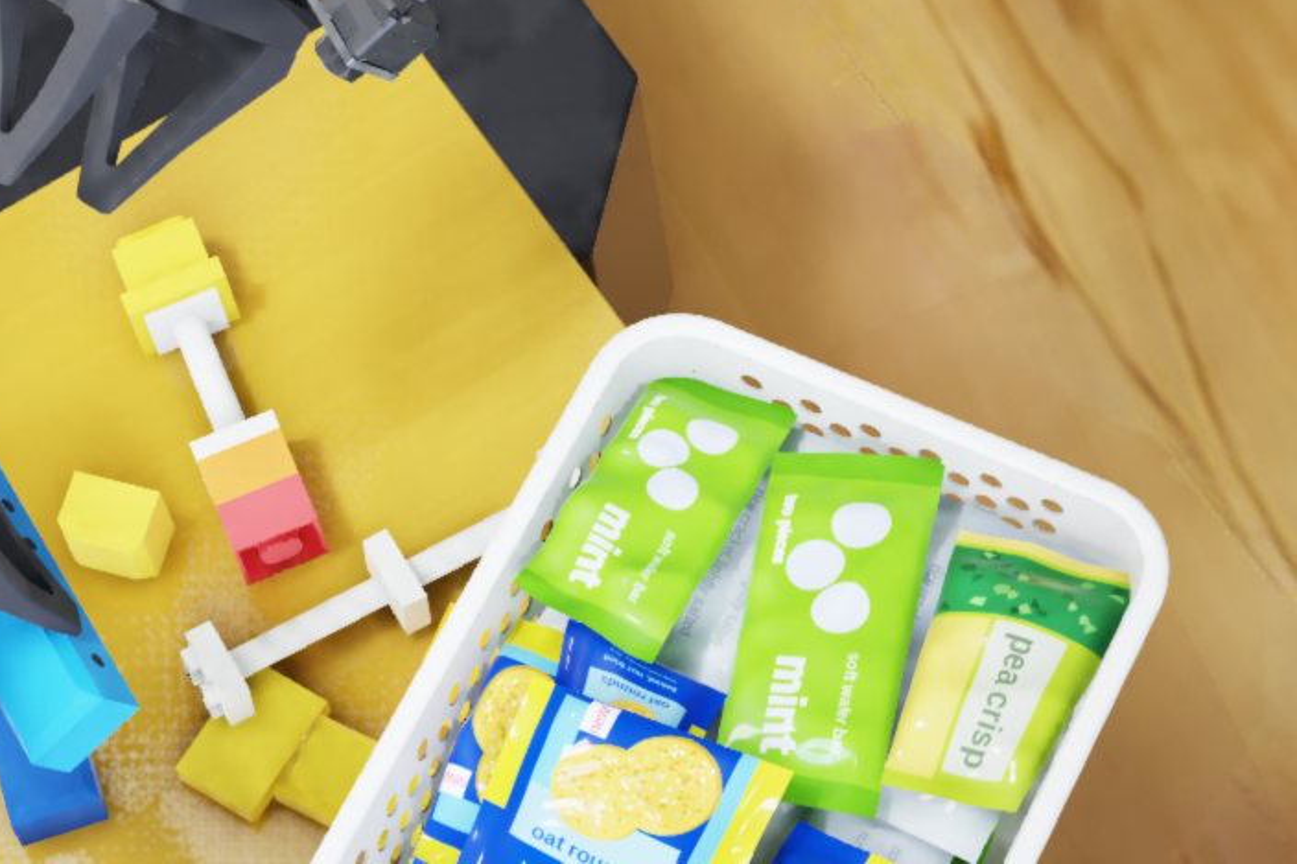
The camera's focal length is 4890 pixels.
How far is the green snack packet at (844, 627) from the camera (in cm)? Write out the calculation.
Real size ≈ 5.5 cm
Edges: (744, 607), (909, 640)
Apparent size = √((909 − 744)² + (640 − 607)²) = 168 px
Distance = focal length × real size ÷ apparent size = 4890 × 5.5 ÷ 168 = 160.1 cm
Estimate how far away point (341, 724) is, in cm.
170.9
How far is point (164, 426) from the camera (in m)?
1.784
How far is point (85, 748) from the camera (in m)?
1.521
